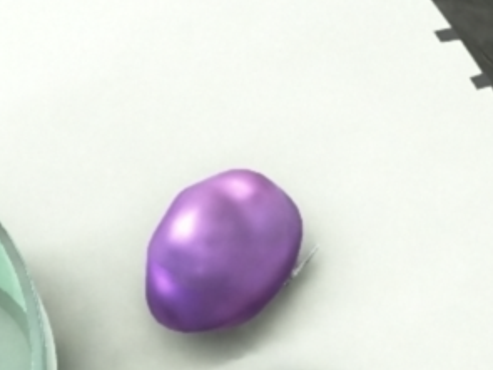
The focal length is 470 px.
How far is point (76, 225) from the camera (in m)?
0.250
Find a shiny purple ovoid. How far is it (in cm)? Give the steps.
Position in the image: (206, 241)
Edge pixels: (155, 318), (282, 191)
Span in the image = √((282 − 155)² + (318 − 191)²) = 180 px
Real span ≈ 7.6 cm
Depth = focal length × real span ÷ span in the image = 470 × 7.6 ÷ 180 = 19.8 cm
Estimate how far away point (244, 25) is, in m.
0.294
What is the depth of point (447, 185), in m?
0.261
